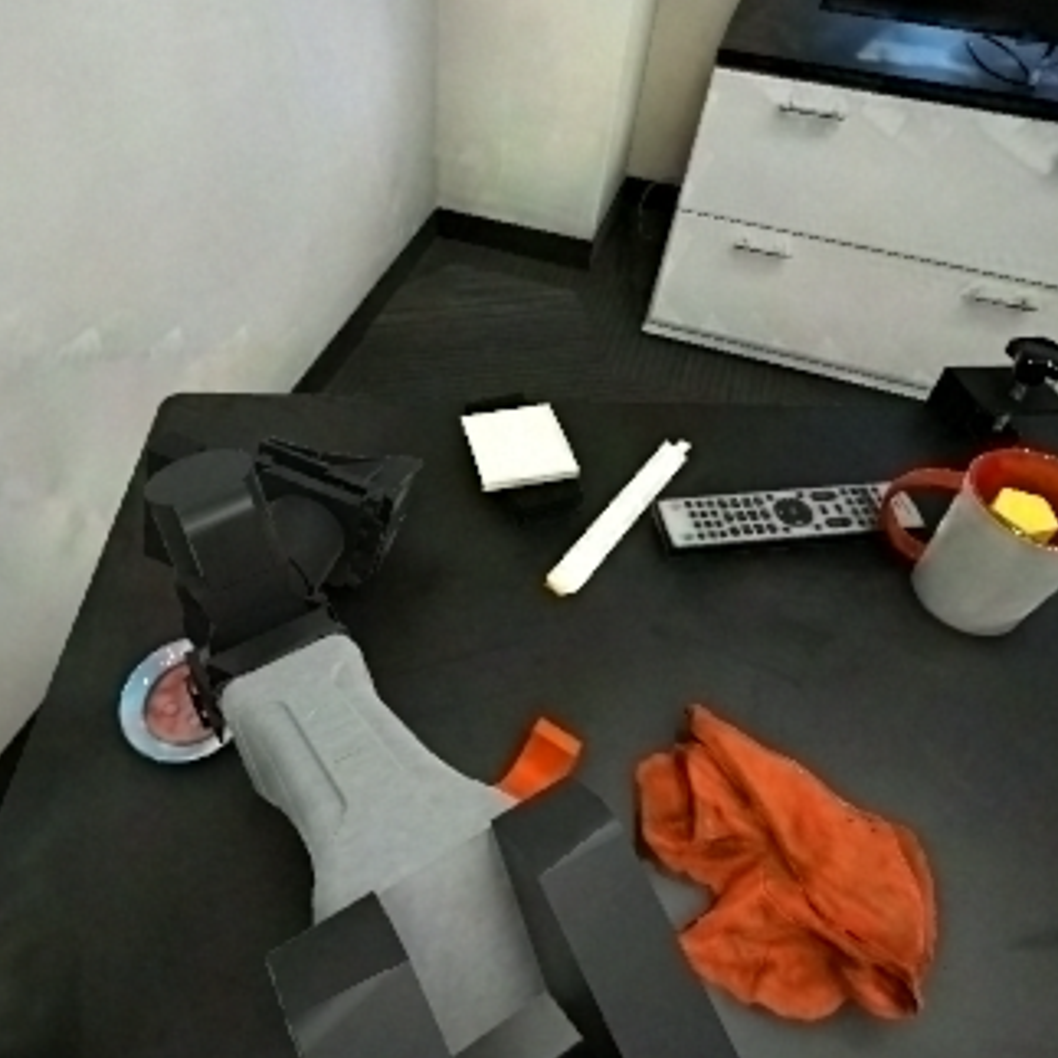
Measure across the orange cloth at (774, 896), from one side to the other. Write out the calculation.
Physical size ~ 12.0 cm
Edges: (720, 987), (835, 796)
Size in the image = sqrt((835 - 720)**2 + (987 - 796)**2) = 223 px
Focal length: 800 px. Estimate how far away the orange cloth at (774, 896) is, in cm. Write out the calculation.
Distance from the camera = focal length * physical size / size in the image = 800 * 12.0 / 223 = 43.0 cm
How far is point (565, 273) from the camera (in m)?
2.350
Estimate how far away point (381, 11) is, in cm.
173.2
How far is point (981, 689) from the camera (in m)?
0.546
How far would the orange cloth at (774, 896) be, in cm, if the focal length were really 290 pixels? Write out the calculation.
Distance from the camera = focal length * physical size / size in the image = 290 * 12.0 / 223 = 15.6 cm
